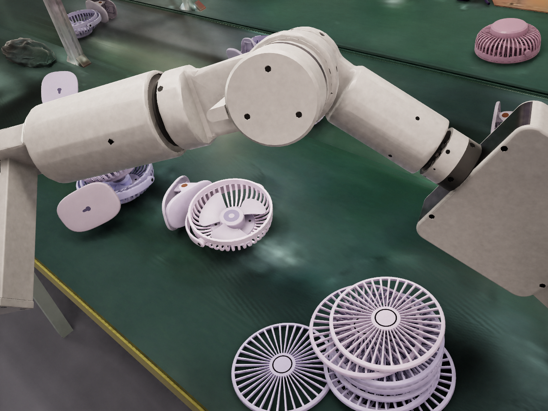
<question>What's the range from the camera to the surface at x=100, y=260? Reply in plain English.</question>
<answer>Its depth is about 0.943 m.</answer>
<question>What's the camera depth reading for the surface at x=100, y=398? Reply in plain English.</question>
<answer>1.624 m or so.</answer>
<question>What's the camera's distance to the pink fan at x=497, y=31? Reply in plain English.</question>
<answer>It's roughly 1.207 m from the lens.</answer>
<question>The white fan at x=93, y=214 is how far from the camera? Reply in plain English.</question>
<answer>The white fan at x=93, y=214 sits about 0.957 m away.</answer>
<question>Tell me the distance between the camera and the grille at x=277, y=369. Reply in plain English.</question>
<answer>Roughly 0.712 m from the viewpoint.</answer>
